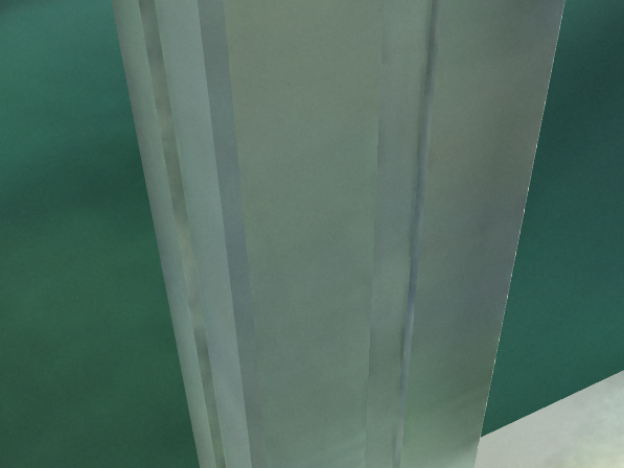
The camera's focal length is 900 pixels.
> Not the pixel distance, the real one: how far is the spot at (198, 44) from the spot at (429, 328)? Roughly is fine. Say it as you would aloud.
Seven centimetres
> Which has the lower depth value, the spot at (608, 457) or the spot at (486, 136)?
The spot at (486, 136)
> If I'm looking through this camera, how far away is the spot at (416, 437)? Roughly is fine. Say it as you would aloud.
Sixteen centimetres
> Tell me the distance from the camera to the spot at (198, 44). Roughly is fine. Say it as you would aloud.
Ten centimetres
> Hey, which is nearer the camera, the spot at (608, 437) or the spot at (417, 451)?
The spot at (417, 451)
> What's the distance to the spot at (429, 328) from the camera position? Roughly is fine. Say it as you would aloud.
Fifteen centimetres
